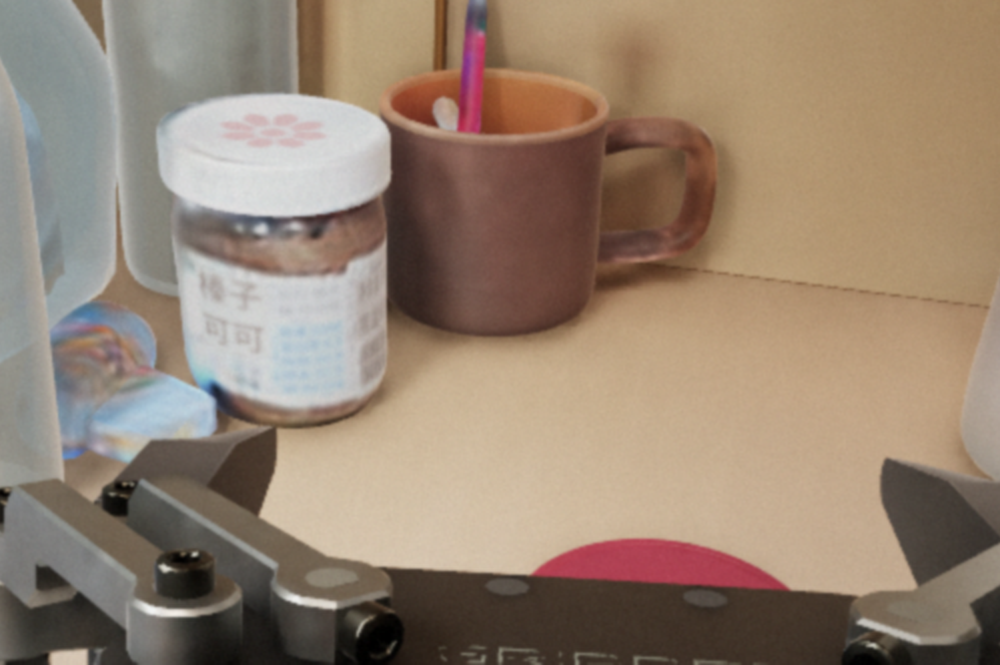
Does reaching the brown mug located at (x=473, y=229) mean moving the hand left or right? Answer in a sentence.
In the photo, the brown mug located at (x=473, y=229) is found to the left of the gripper.
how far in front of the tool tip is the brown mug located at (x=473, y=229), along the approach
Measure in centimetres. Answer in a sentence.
The brown mug located at (x=473, y=229) lies ahead of the gripper tips, along the gripper axis, by 32.3 cm.
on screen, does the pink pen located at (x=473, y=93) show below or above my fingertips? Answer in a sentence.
The pink pen located at (x=473, y=93) appears above the fingertips in the photo.
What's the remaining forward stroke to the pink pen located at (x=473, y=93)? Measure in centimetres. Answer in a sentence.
Looking down the gripper's axis, the fingertips are behind the pink pen located at (x=473, y=93) by 37.6 cm.
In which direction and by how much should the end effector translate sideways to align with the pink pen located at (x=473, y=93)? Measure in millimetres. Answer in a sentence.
Measured left/right from the fingertips, the pink pen located at (x=473, y=93) sits 32 mm left.
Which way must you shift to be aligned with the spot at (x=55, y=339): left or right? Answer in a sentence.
Horizontally, the spot at (x=55, y=339) is offset from the gripper to the left.
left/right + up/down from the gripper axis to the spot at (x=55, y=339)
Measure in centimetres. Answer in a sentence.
To center the spot at (x=55, y=339) on the tool axis, the gripper moves 18.3 cm left and 4.2 cm down.
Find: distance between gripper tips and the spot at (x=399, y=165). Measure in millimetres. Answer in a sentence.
The straight-line distance between the gripper tips and the spot at (x=399, y=165) is 339 mm.
